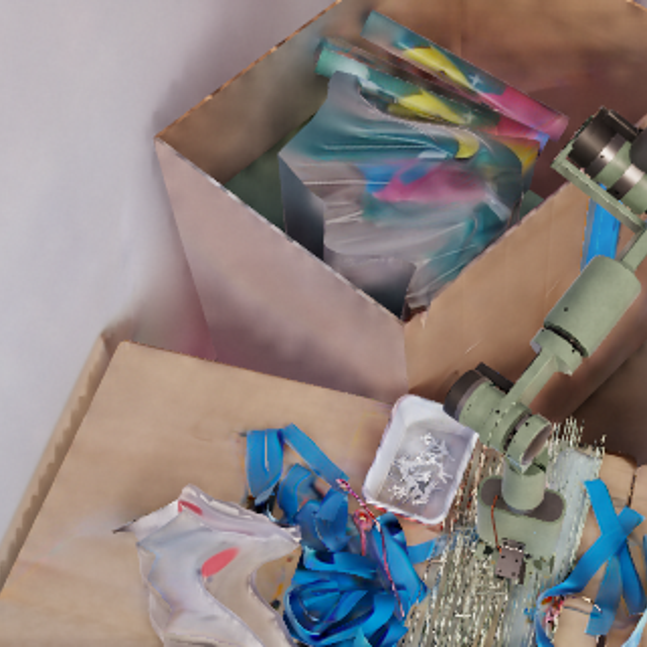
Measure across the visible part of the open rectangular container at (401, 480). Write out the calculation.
Real size: about 11.7 cm
Opposite edges: (380, 444), (462, 477)
Apparent size = sqrt((462 - 380)^2 + (477 - 444)^2) = 88 px
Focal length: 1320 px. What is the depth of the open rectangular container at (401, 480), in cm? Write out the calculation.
Distance from the camera = focal length * real size / apparent size = 1320 * 11.7 / 88 = 175.5 cm
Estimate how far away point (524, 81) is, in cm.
225.5
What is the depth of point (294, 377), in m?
2.131
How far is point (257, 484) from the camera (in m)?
1.780
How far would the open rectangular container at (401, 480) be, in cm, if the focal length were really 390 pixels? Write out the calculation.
Distance from the camera = focal length * real size / apparent size = 390 * 11.7 / 88 = 51.9 cm
